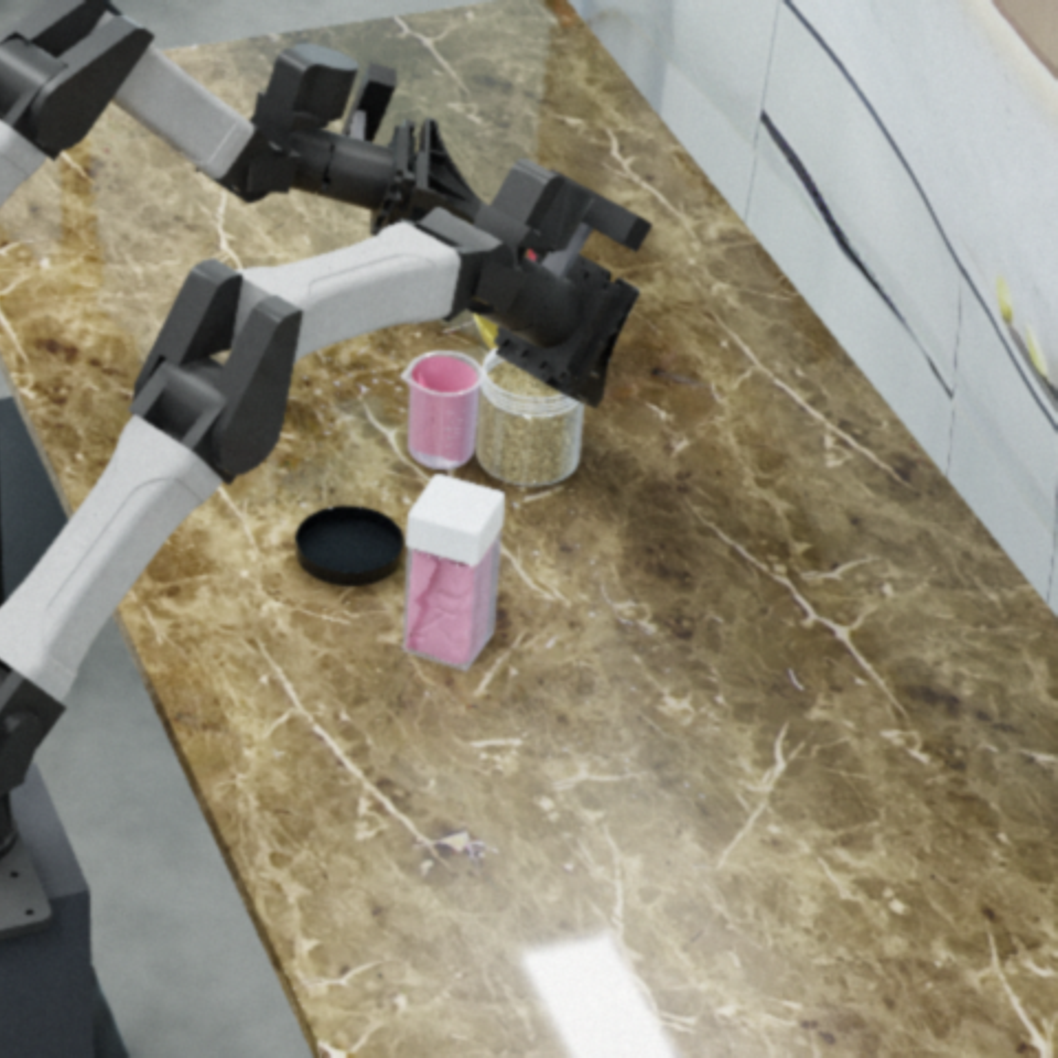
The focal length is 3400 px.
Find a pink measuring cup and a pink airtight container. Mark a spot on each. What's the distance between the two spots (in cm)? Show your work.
Pink measuring cup: pixel (450, 404), depth ≈ 274.2 cm
Pink airtight container: pixel (468, 620), depth ≈ 255.6 cm
Gap across the image ≈ 17.0 cm
Depth gap = 274.2 − 255.6 = 18.6 cm
Straight-line distance = √(gap across the image² + depth gap²) = √(17.0² + 18.6²) = 25.2 cm
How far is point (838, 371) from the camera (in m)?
2.918
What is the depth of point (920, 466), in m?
2.813
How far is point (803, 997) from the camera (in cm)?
232.8
